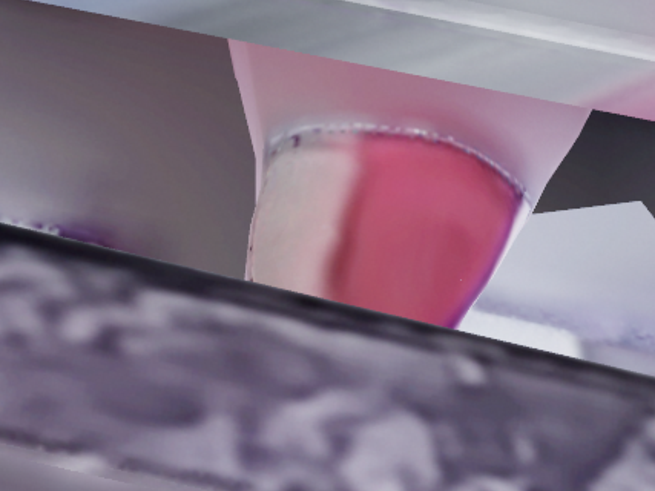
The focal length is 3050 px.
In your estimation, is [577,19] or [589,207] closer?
[577,19]

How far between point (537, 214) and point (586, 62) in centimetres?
10.6

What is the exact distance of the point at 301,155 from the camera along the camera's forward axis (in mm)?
655

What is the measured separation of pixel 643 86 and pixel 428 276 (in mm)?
61

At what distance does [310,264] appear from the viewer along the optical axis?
0.644 m

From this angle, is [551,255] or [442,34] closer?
[442,34]

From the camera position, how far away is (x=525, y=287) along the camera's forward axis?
2.345 ft

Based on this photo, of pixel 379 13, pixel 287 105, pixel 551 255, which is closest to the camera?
pixel 379 13

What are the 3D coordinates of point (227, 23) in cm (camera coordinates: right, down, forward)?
(-2.0, -4.5, 62.4)

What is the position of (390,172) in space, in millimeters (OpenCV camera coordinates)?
(13, -16, 651)

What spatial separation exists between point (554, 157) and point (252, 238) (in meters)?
0.074

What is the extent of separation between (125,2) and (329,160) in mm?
61

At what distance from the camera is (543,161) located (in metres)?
0.678

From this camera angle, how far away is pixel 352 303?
25.27 inches

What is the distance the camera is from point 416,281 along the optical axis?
2.113ft

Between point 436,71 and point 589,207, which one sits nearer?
point 436,71

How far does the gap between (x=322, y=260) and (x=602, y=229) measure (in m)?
0.107

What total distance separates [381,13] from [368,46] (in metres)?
0.012

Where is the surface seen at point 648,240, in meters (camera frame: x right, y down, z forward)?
(0.076, -0.001, 0.729)

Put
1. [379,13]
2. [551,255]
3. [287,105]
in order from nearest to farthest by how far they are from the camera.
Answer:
[379,13]
[287,105]
[551,255]

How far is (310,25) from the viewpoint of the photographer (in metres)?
0.622

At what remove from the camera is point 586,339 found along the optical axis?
71.1cm

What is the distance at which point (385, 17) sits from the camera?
618mm
